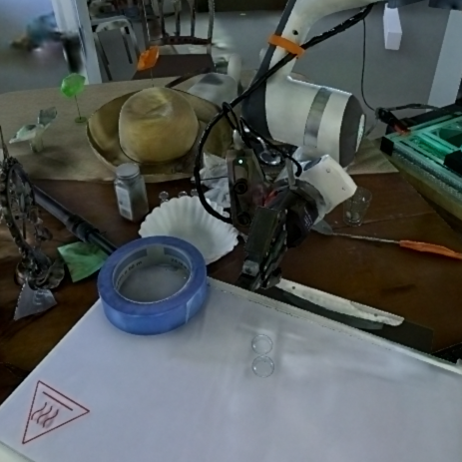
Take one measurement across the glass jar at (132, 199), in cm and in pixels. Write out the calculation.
Physical span ≈ 5.5 cm
Opposite edges: (116, 202), (146, 197)
Span in pixels = √((146 - 116)² + (202 - 197)²) = 30 px
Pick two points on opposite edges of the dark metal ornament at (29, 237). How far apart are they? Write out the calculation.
Physical span ≈ 21.0 cm
Opposite edges: (15, 157), (37, 283)
Span in pixels = √((37 - 15)² + (283 - 157)²) = 128 px
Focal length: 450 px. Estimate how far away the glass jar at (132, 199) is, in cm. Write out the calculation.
Depth = focal length · physical span / span in pixels = 450 · 5.5 / 30 = 82.5 cm
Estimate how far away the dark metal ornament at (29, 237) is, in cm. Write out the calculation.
Depth = focal length · physical span / span in pixels = 450 · 21.0 / 128 = 73.8 cm
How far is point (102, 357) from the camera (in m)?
0.398
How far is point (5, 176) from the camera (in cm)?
61.0
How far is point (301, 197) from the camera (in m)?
0.619
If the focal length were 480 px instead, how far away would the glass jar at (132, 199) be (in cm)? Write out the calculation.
Depth = focal length · physical span / span in pixels = 480 · 5.5 / 30 = 88.0 cm
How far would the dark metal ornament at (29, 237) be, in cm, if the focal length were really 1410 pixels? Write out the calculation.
Depth = focal length · physical span / span in pixels = 1410 · 21.0 / 128 = 231.3 cm
